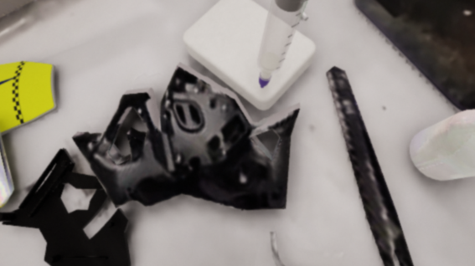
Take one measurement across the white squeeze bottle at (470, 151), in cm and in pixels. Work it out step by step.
Real size ≈ 2.8 cm
Opposite edges: (464, 110), (474, 175)
Size in the image = √((474 − 464)² + (175 − 110)²) = 66 px
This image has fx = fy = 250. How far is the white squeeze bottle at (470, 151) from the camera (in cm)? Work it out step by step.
Depth = focal length × real size ÷ size in the image = 250 × 2.8 ÷ 66 = 10.6 cm
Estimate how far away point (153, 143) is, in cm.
12.1
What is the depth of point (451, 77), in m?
0.146
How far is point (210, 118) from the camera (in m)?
0.122
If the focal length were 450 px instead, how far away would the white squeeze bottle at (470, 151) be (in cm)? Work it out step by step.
Depth = focal length × real size ÷ size in the image = 450 × 2.8 ÷ 66 = 19.1 cm
